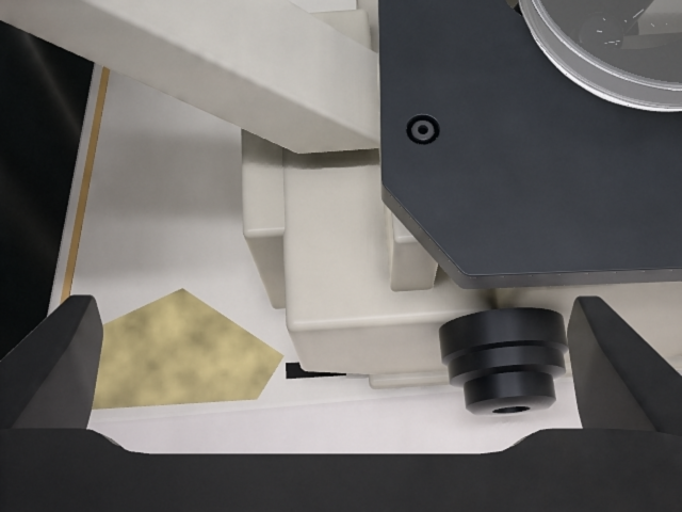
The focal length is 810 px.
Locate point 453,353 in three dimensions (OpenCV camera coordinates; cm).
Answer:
(4.1, 3.5, 29.5)

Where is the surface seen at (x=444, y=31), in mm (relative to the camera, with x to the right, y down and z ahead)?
(34, -73, 266)

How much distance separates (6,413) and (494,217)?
0.525 feet

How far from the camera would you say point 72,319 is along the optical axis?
0.14 m

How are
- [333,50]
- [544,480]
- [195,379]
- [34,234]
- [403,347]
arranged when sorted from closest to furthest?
[544,480] → [333,50] → [403,347] → [195,379] → [34,234]

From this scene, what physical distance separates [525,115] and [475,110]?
0.02m

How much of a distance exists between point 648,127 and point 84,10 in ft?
0.56

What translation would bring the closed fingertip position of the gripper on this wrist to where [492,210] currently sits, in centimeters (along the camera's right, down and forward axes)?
(4.7, -2.5, 9.3)

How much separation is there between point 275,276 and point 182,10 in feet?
0.48

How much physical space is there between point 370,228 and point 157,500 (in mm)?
280

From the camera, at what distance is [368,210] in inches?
12.34

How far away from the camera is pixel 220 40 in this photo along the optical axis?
248mm

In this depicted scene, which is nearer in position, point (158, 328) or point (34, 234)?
point (158, 328)

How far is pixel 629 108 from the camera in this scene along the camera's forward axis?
253 mm

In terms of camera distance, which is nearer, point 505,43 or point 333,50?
point 505,43

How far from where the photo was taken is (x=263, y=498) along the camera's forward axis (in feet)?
0.11

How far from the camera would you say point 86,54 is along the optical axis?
0.24m

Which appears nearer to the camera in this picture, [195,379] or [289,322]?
[289,322]

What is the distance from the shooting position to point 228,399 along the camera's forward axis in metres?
0.39

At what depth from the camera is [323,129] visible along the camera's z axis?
0.29 m

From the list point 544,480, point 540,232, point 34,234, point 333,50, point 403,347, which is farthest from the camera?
point 34,234

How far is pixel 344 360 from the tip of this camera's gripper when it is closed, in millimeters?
200

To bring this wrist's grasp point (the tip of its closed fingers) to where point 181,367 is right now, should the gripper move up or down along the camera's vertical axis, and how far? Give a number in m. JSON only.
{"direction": "down", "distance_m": 0.044}

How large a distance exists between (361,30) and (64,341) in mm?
244

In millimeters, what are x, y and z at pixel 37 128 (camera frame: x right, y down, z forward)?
(-230, -97, 616)

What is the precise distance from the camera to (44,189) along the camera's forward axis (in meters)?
0.65

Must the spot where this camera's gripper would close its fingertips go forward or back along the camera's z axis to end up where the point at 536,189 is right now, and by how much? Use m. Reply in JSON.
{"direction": "forward", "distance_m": 0.095}
